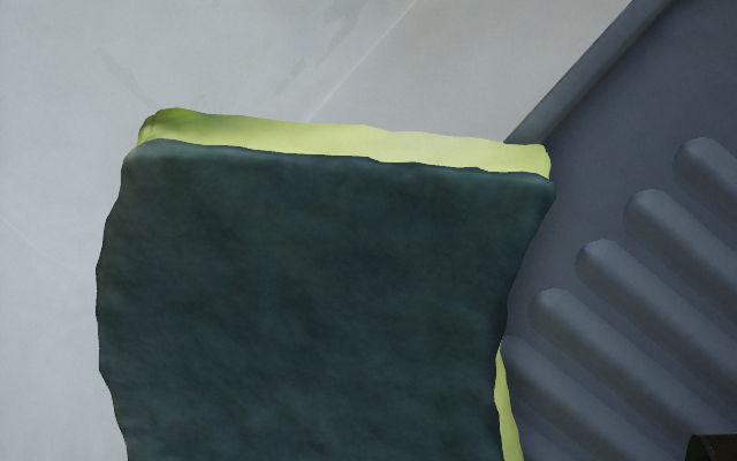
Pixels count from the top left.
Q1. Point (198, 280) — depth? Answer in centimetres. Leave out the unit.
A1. 14.1

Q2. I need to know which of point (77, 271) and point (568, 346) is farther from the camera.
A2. point (77, 271)

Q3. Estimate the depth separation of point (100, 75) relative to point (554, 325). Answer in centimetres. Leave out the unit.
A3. 20.1

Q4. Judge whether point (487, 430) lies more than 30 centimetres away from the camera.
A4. No

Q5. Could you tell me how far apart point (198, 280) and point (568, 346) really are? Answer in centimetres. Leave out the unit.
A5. 7.5

